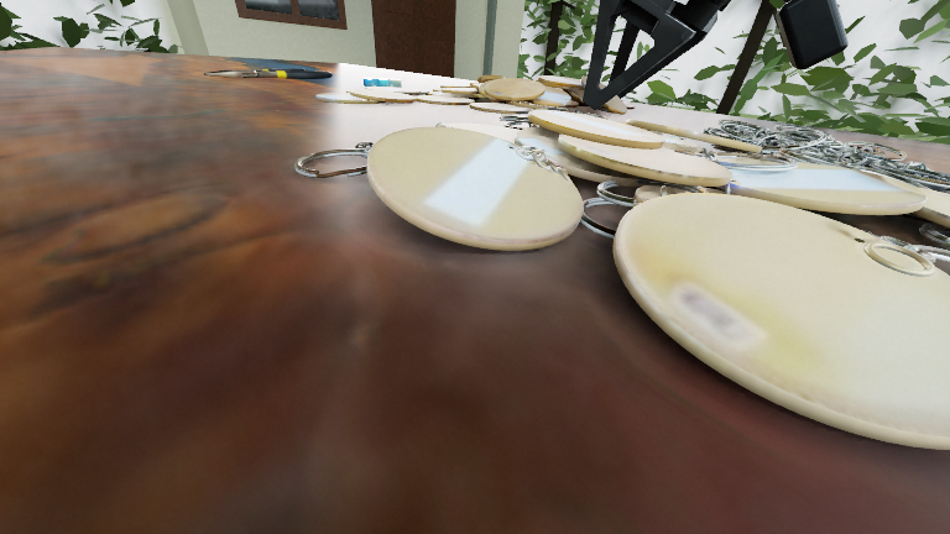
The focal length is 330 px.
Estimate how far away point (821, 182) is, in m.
0.094
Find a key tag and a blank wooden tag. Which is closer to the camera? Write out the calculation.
Key tag: pixel (507, 207), depth ≈ 7.0 cm
Blank wooden tag: pixel (380, 98), depth ≈ 24.1 cm
Comparison: 7.0 < 24.1
Answer: key tag
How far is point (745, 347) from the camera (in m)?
0.040
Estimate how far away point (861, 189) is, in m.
0.088
